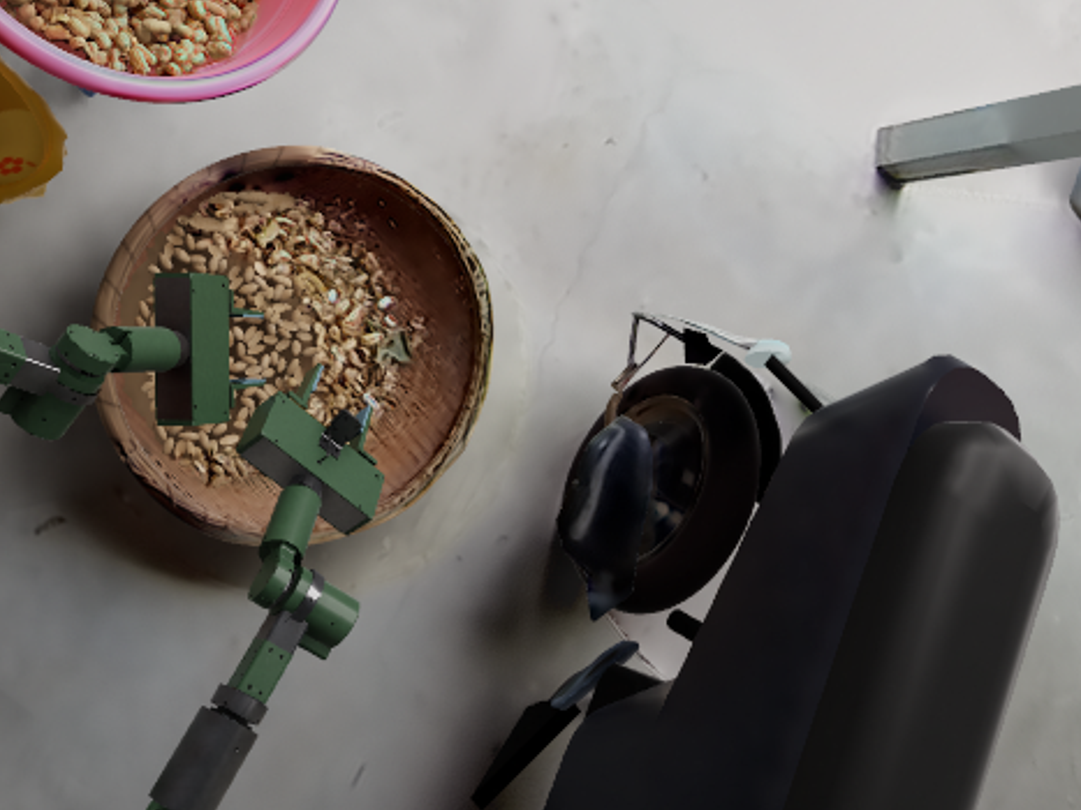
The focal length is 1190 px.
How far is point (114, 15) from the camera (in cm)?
111.6
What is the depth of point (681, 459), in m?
1.614
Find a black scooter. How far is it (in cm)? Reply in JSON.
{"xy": [883, 621], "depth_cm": 122.8}
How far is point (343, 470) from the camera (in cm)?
126.6
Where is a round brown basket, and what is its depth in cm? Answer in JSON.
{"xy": [466, 315], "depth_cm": 163.1}
